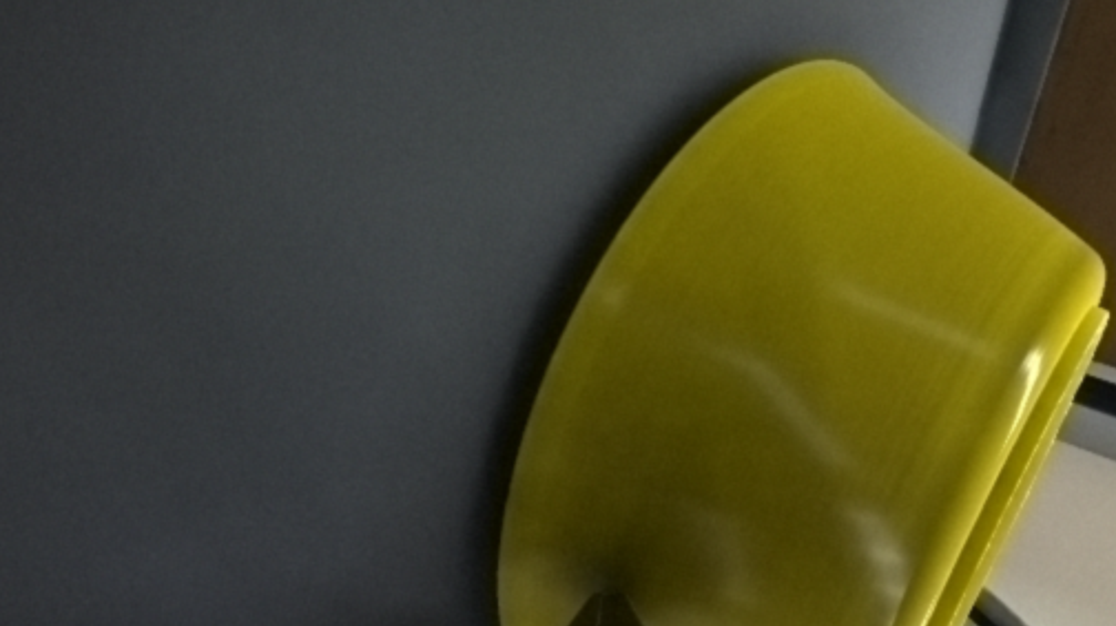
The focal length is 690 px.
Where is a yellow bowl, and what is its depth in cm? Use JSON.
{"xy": [680, 432], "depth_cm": 11.1}
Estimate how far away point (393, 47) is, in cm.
7.7
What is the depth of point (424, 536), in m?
0.113
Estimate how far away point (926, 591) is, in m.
0.106
